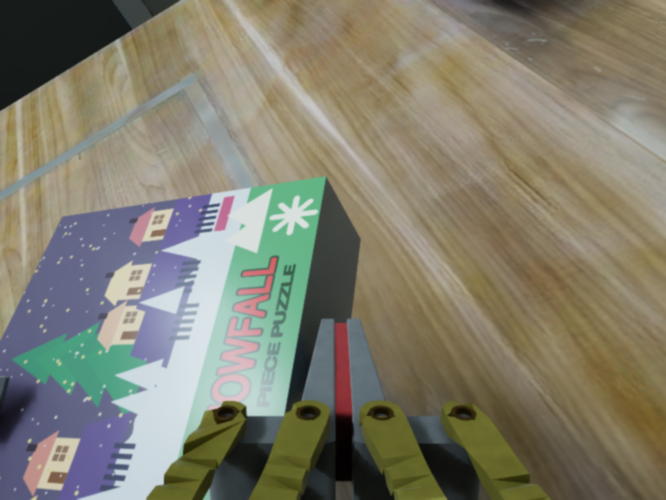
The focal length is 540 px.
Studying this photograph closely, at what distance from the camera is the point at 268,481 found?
0.351 feet

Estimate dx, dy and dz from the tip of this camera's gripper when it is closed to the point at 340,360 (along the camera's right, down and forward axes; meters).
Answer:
(-0.001, -0.003, -0.028)

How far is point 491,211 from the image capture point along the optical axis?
40.3cm

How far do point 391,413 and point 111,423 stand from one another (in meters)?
0.12

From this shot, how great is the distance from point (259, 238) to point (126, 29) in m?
1.95

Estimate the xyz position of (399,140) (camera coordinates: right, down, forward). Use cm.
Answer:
(5.9, -9.8, 47.8)

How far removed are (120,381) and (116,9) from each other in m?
1.94

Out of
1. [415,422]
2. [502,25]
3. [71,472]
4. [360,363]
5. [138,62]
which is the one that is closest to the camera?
[415,422]

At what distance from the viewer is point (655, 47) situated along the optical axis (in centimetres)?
50.7

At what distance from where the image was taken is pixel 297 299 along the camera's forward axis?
0.638 ft

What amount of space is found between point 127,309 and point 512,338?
23.6 cm

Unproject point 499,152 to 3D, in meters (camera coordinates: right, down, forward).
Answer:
(0.134, -0.079, 0.432)

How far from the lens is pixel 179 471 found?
10.9 cm

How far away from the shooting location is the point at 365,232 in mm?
433

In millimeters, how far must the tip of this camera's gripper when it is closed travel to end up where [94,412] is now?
94

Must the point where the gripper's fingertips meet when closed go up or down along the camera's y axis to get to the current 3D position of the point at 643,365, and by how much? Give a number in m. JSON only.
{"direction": "down", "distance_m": 0.030}

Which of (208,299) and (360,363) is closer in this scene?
(360,363)

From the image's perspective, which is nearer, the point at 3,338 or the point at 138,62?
the point at 3,338

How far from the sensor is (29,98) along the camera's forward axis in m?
0.79

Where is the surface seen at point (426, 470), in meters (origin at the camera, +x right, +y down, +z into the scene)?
(0.019, 0.045, 0.109)

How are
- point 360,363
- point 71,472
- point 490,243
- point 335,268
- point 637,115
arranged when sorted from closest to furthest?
point 360,363 → point 71,472 → point 335,268 → point 490,243 → point 637,115

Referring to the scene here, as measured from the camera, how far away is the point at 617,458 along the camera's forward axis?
0.29m

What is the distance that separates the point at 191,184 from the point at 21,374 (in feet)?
1.13

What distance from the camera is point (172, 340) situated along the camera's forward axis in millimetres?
205

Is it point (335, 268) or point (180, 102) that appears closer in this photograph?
point (335, 268)

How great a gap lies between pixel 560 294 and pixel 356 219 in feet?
0.56

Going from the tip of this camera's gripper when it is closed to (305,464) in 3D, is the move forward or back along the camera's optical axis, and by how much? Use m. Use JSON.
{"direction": "back", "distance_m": 0.080}
